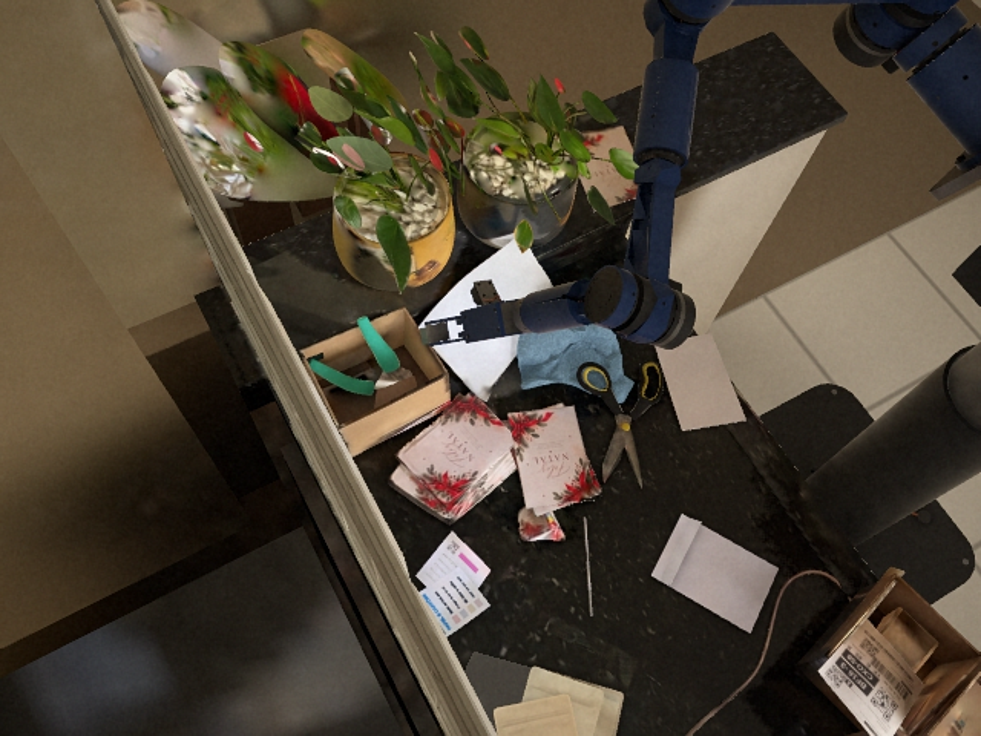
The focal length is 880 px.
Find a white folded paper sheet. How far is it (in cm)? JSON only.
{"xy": [716, 563], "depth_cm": 121.3}
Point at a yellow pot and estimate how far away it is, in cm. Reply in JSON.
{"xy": [403, 200], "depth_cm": 120.4}
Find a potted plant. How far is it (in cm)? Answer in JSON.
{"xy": [512, 157], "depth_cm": 124.1}
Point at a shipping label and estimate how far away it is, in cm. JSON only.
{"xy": [883, 699], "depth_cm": 103.7}
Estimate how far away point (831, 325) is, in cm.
243.4
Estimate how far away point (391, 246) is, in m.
1.036
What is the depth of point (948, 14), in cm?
100.4
